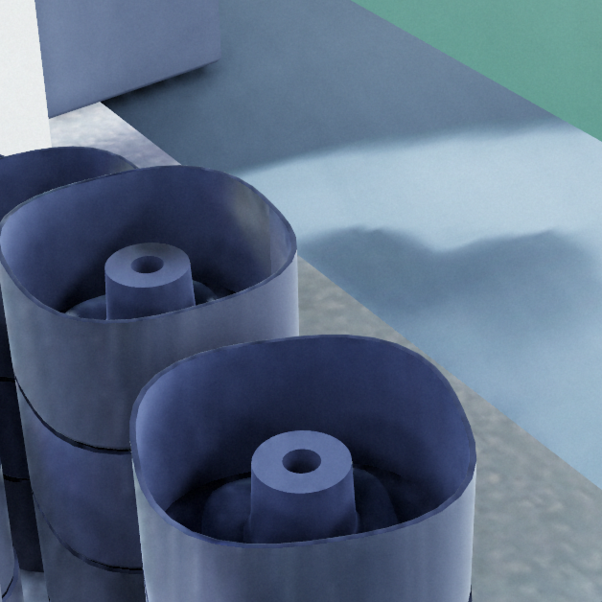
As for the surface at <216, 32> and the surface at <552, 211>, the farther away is the surface at <216, 32>.
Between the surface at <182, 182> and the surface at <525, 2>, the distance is 23.1 inches.
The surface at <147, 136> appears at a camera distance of 36.1 inches.
